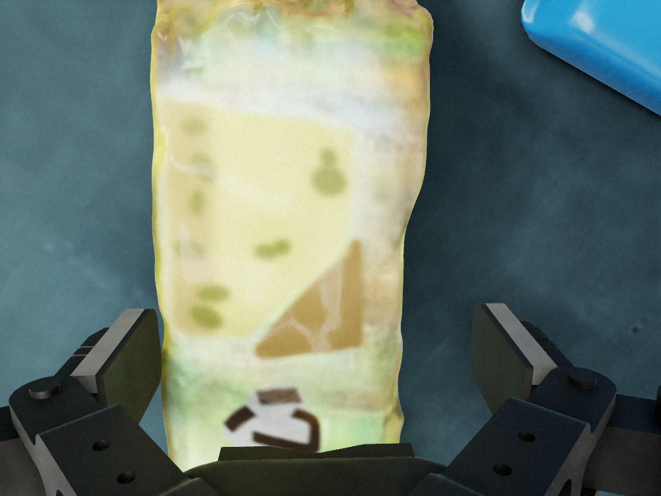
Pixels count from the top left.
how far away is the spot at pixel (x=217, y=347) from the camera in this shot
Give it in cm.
12.3cm
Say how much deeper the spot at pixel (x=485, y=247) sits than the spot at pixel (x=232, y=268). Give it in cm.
5.5cm
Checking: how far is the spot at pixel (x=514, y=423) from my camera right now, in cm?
8.3cm
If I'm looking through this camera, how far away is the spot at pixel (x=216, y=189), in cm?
11.3cm
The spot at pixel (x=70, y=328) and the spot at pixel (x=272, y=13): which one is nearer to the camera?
The spot at pixel (x=272, y=13)
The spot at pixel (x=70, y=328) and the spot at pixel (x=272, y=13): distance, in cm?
12.3cm
